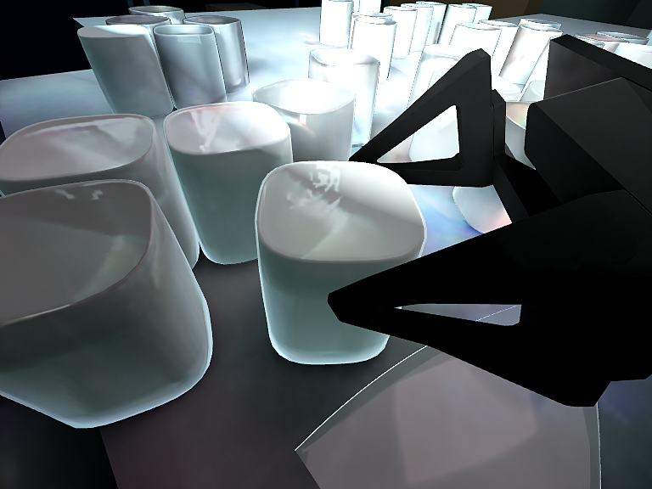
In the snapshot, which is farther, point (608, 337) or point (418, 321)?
point (418, 321)

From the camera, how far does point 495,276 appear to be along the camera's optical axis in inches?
2.43

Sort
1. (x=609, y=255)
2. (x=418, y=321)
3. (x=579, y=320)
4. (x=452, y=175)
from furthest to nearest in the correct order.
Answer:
(x=452, y=175) > (x=418, y=321) > (x=579, y=320) > (x=609, y=255)

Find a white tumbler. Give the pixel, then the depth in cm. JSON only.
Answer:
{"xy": [128, 59], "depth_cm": 33.0}

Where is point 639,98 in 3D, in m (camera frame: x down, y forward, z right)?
(-0.038, 0.074, 0.082)

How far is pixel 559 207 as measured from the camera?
0.061m

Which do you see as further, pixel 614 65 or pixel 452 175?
pixel 452 175

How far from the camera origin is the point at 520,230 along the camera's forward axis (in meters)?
0.064

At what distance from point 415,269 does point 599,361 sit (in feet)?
0.152

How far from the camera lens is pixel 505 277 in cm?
6.0

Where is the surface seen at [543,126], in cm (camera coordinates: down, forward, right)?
(-3.5, 8.5, 6.5)

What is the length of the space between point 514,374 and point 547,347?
14 millimetres

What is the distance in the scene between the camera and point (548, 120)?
0.269ft

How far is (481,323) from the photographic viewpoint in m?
0.096

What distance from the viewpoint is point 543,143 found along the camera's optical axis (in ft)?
0.286

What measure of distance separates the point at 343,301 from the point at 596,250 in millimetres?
64

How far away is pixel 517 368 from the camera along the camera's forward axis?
8.6 centimetres

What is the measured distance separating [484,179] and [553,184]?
0.080m
